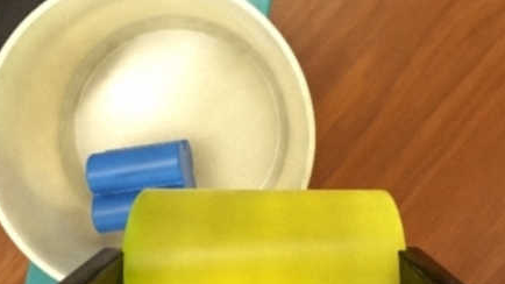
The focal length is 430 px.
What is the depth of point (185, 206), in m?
0.09
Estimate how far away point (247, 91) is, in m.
0.22
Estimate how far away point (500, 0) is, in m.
0.22
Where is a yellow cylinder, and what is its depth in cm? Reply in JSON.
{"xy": [314, 264], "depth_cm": 8.6}
